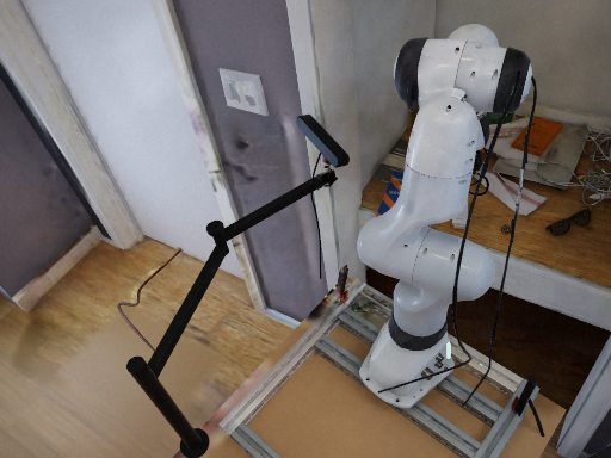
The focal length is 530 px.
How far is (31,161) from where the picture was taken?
2284 millimetres

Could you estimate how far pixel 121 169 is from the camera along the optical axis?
91.79 inches

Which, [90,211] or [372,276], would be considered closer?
[372,276]

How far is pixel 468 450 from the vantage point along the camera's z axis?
42.39 inches

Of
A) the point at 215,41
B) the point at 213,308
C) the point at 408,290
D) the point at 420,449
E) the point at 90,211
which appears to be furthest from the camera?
the point at 90,211

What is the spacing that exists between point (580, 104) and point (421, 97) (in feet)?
3.595

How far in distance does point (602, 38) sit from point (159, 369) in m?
1.481

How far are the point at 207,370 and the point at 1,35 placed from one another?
4.709ft

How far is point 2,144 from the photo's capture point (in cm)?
215.4

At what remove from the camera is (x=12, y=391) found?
2185 mm

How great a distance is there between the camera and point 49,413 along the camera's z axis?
6.877 ft

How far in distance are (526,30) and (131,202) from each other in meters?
1.811

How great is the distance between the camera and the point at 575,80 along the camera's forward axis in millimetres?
1640

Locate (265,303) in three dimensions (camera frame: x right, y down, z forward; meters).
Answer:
(-0.169, 0.315, 2.233)

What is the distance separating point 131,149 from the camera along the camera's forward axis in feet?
7.039

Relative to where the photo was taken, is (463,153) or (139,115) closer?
(463,153)

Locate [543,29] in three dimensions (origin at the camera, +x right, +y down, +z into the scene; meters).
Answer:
(0.714, -0.599, 1.587)
